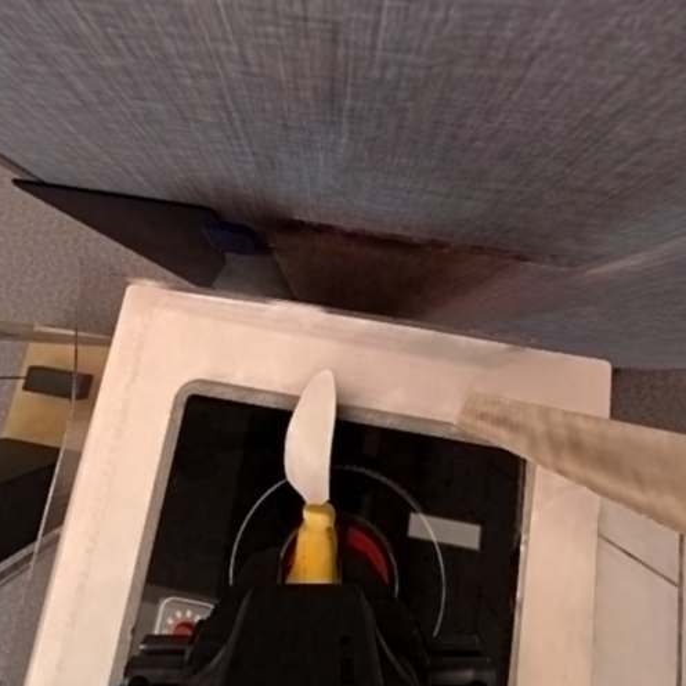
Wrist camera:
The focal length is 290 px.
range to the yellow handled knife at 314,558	0.127 m.
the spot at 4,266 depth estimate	0.767 m.
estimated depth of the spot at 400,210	0.193 m.
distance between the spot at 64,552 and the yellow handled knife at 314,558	0.143 m.
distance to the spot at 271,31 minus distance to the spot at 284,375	-0.078 m.
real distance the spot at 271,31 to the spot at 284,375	0.145 m.
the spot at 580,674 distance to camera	0.168 m.
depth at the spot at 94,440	0.159 m.
